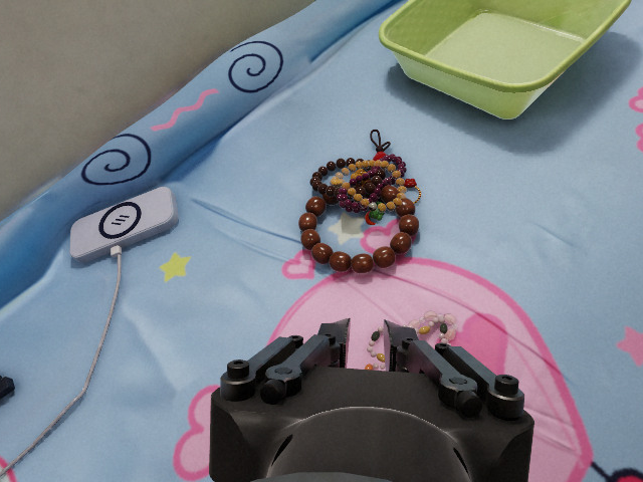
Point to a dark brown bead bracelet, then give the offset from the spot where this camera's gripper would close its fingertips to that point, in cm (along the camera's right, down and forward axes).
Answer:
(330,193), offset (-1.8, -8.8, 13.4)

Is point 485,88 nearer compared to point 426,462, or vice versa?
point 426,462

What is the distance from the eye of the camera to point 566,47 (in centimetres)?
42.7

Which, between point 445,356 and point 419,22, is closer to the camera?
point 445,356

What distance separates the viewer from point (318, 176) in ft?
1.311

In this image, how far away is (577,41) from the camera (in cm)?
42.8

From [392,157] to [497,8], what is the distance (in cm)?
25.2

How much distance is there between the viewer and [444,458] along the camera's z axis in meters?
0.085

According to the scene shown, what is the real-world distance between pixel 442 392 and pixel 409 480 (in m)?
0.054

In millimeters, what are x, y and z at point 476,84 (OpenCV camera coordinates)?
(138, -139, 372)

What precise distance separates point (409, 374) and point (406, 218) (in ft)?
0.700

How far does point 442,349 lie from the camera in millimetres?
160

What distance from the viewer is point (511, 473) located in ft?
0.360

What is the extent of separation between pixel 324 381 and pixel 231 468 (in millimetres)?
36

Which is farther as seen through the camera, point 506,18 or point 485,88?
point 506,18

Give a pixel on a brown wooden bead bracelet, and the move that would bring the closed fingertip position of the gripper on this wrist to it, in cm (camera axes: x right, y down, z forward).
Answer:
(409, 224), offset (4.6, -6.0, 10.2)

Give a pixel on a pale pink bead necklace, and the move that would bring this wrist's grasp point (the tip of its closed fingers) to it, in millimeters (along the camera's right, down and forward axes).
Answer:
[450,334], offset (66, 20, 58)

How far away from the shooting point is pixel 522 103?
1.207 ft

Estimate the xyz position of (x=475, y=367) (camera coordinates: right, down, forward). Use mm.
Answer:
(50, 41, 134)

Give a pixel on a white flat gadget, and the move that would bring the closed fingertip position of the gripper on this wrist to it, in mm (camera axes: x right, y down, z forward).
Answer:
(153, 206), offset (-189, -80, 187)

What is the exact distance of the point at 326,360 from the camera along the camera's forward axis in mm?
161
